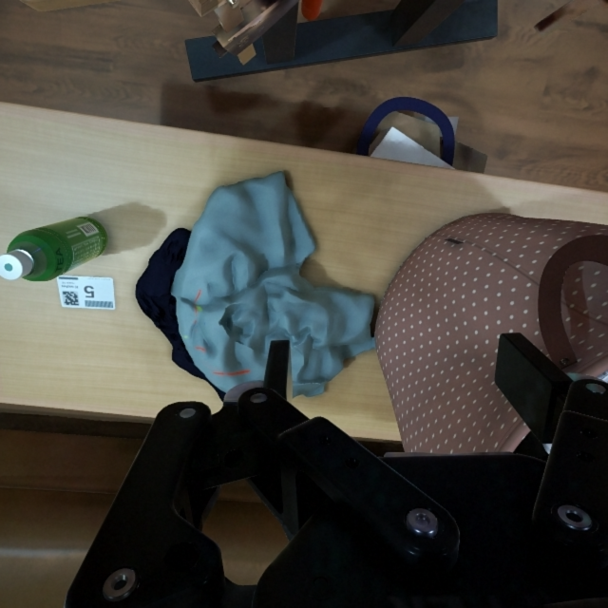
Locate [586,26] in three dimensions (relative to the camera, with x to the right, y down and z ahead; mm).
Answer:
(663, -651, 1018)

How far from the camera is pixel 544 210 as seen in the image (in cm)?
69.8

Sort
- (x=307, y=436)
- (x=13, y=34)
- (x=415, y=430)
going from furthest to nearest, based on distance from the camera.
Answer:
(x=13, y=34) > (x=415, y=430) > (x=307, y=436)

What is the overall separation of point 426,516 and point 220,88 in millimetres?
1118

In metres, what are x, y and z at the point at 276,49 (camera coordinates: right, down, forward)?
(-0.052, -0.484, 0.827)

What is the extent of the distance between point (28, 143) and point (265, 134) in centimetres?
55.6

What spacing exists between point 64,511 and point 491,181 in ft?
3.46

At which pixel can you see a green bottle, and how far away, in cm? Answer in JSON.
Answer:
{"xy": [49, 262], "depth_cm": 52.3}

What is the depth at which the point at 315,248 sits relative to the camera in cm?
69.2

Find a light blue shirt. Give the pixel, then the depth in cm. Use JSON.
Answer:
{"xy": [254, 232], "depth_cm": 65.2}

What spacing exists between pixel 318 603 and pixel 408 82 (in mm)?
1157

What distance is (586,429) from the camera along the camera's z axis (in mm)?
95

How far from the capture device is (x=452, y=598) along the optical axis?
0.07 m

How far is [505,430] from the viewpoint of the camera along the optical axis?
351 millimetres

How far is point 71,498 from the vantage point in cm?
96.4

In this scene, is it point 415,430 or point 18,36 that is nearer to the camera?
point 415,430

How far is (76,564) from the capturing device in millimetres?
870

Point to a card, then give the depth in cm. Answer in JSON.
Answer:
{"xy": [80, 294], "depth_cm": 70.6}

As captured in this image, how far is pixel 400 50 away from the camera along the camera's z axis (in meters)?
0.95

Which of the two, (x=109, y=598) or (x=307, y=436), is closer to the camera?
(x=109, y=598)
